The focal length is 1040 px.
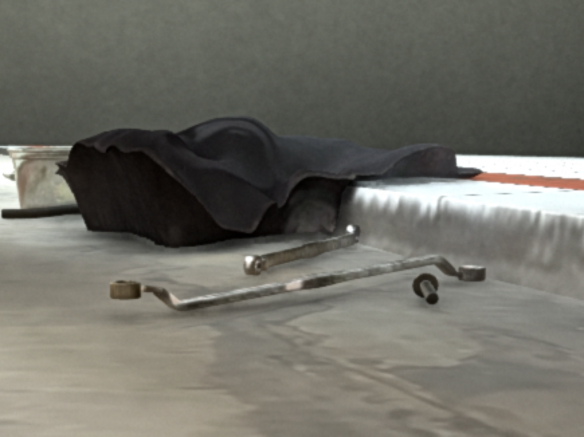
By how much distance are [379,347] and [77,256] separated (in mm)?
330

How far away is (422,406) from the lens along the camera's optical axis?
0.953 ft

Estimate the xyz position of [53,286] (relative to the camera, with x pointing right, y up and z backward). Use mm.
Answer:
(-120, -35, -539)

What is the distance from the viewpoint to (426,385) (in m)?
0.315

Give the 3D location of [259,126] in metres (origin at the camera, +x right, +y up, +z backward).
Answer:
(-0.022, 0.066, -0.764)

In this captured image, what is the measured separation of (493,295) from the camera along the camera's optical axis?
48.4 centimetres

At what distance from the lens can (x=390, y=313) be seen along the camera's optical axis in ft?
1.464

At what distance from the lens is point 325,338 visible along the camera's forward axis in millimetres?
394

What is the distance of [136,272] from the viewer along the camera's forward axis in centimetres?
58.9

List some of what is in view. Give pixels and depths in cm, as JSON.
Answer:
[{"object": "dark cloth rag", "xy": [222, 168], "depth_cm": 71.3}, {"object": "silver double ring spanner", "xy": [257, 267], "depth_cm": 56.8}, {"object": "silver ring wrench", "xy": [120, 287], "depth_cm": 44.1}]

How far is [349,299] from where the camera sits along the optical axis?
0.486 meters

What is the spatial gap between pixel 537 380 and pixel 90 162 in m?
0.506

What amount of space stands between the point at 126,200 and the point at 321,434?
50.4cm

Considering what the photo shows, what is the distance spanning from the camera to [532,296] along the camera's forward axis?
0.477m
